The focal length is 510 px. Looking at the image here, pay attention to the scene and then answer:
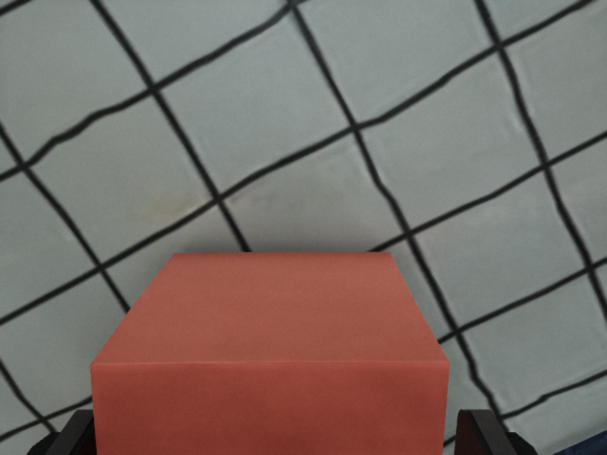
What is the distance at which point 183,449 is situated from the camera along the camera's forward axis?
0.335ft

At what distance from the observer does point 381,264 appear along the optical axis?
0.493 feet

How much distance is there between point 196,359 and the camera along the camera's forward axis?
9.8 cm

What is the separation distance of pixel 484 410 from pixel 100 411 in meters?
0.085

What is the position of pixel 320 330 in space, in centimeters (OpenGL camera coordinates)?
(0.4, -2.2, -11.0)

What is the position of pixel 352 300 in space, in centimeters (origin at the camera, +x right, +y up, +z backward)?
(1.2, -1.8, -12.5)

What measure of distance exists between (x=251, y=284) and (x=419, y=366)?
0.175 ft

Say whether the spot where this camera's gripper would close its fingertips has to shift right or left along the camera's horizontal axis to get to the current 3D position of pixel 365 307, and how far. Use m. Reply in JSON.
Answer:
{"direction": "right", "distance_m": 0.019}

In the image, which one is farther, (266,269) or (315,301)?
(266,269)

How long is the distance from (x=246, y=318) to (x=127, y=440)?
34 mm

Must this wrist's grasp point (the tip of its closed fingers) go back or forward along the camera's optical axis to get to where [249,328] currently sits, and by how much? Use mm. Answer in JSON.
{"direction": "back", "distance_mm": 22}

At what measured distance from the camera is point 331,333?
108 millimetres

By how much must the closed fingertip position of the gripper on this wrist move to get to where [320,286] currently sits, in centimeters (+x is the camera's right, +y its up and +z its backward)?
(0.9, 3.6, -0.1)

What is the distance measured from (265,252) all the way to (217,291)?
0.111 ft

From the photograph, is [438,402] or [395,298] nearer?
[438,402]

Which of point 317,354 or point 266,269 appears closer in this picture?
point 317,354

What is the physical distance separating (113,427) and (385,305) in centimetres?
6.4

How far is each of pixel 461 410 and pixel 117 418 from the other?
0.078 m

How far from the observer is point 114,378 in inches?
3.86

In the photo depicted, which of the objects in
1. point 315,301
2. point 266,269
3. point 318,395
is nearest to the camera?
point 318,395

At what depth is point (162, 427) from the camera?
10.1 centimetres

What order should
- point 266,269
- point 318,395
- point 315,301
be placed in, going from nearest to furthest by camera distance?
point 318,395 < point 315,301 < point 266,269

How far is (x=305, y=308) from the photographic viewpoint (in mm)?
121

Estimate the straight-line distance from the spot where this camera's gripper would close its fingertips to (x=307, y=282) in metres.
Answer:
0.037

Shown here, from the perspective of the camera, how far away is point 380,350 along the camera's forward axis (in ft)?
0.332

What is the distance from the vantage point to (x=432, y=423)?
0.100 metres

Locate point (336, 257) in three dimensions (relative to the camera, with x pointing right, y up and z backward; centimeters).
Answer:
(1.0, -0.9, -15.7)
